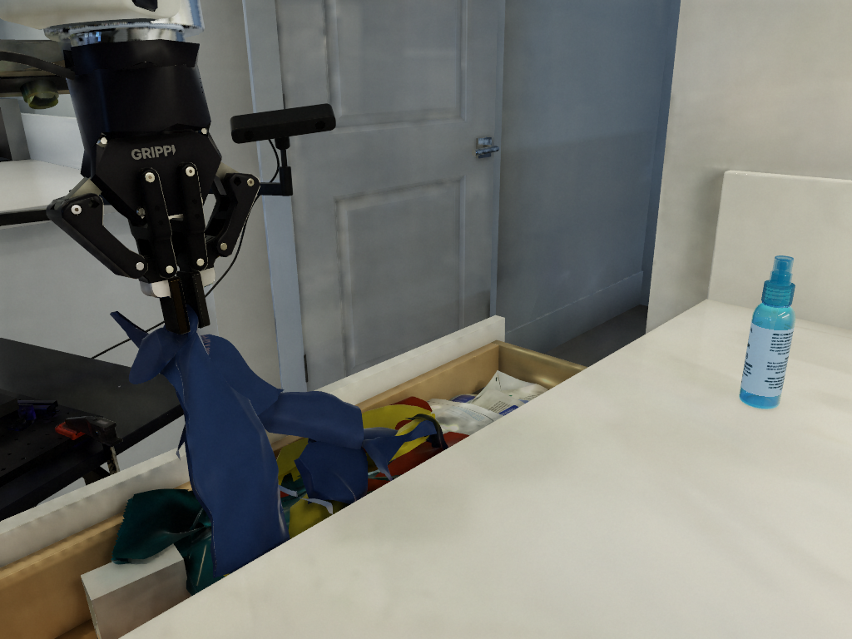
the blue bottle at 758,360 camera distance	538 mm
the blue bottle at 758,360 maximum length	103 mm
